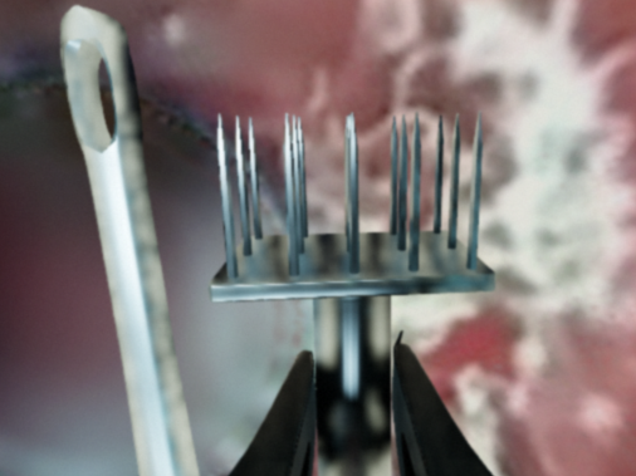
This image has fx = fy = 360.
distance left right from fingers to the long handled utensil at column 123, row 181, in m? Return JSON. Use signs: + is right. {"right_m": -0.078}
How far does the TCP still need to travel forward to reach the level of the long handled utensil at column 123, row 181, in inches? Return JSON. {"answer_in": 1.9}
